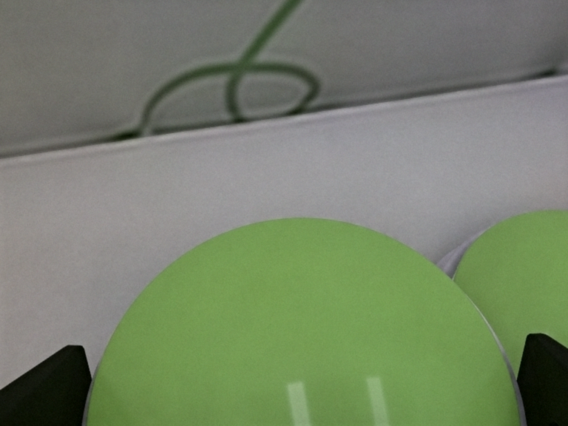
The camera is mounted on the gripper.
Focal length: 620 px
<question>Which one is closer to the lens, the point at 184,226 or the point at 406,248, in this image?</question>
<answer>The point at 406,248</answer>
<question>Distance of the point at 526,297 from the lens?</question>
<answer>Around 0.16 meters</answer>
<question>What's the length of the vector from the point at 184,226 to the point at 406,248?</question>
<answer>Around 0.13 meters</answer>
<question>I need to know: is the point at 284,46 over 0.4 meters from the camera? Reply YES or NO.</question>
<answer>NO</answer>
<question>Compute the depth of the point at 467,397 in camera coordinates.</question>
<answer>Around 0.10 meters</answer>
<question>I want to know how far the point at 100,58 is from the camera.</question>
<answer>Around 0.22 meters</answer>
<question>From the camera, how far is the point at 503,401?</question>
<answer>Around 0.10 meters</answer>
